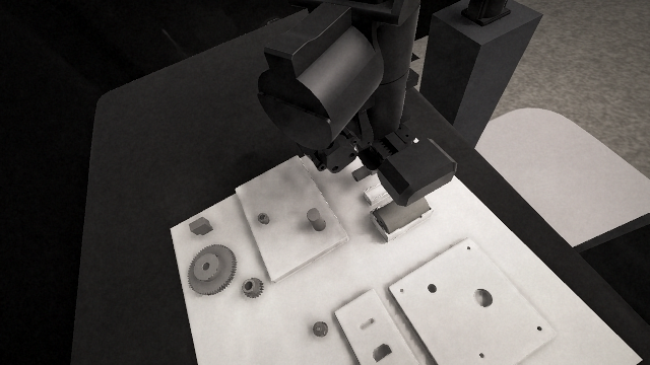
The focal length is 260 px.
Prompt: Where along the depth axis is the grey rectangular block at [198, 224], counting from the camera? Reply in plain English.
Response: Approximately 354 millimeters.

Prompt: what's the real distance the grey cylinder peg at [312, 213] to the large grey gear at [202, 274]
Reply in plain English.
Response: approx 157 millimeters

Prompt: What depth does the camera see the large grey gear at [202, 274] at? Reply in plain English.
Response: 324 millimeters or so.

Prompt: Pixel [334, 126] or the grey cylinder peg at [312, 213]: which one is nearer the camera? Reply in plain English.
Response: Pixel [334, 126], by the look of it.

